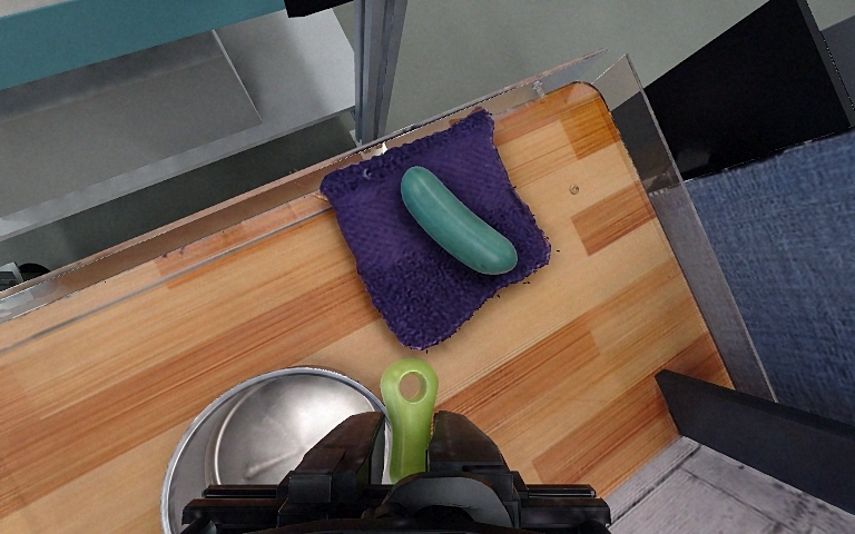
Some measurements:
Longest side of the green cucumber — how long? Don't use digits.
three inches

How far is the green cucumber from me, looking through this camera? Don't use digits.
six inches

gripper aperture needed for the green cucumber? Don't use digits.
one inch

